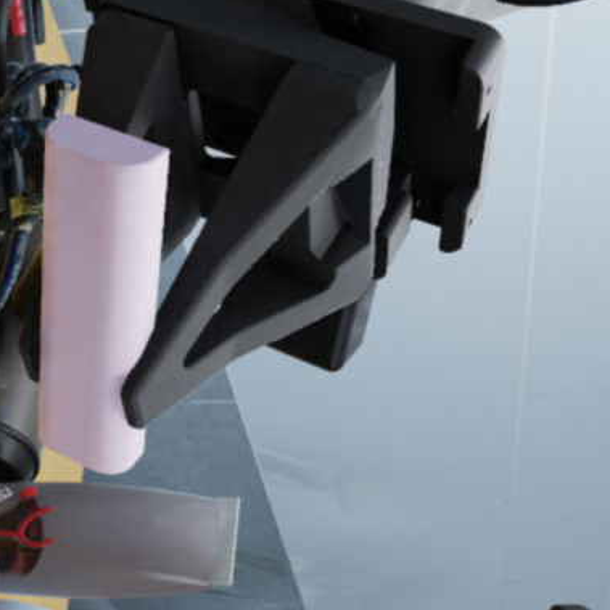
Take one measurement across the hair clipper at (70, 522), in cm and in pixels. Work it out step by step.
Physical span ≈ 4.6 cm
Edges: (66, 598), (73, 481)
Span in the image = sqrt((73 - 66)^2 + (598 - 481)^2) = 117 px
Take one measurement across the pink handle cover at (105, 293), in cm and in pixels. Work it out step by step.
Physical span ≈ 2.3 cm
Edges: (41, 292), (157, 295)
Span in the image = sqrt((157 - 41)^2 + (295 - 292)^2) = 116 px
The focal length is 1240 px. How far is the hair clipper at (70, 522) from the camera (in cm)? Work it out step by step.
Distance from the camera = focal length * physical span / span in the image = 1240 * 4.6 / 117 = 48.8 cm
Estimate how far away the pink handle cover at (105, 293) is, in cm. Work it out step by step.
Distance from the camera = focal length * physical span / span in the image = 1240 * 2.3 / 116 = 24.6 cm
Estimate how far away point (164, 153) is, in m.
0.225
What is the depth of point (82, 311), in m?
0.241
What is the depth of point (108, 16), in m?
0.277
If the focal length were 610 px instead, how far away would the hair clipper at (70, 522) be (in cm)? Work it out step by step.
Distance from the camera = focal length * physical span / span in the image = 610 * 4.6 / 117 = 24.0 cm
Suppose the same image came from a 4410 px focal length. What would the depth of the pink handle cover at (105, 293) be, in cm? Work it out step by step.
Distance from the camera = focal length * physical span / span in the image = 4410 * 2.3 / 116 = 87.4 cm
